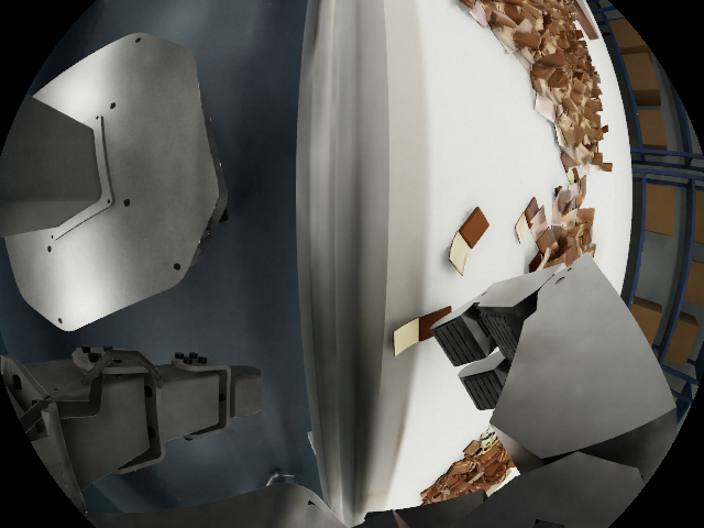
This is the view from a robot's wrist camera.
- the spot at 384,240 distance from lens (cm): 11.1
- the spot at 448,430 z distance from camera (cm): 17.5
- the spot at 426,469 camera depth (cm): 18.3
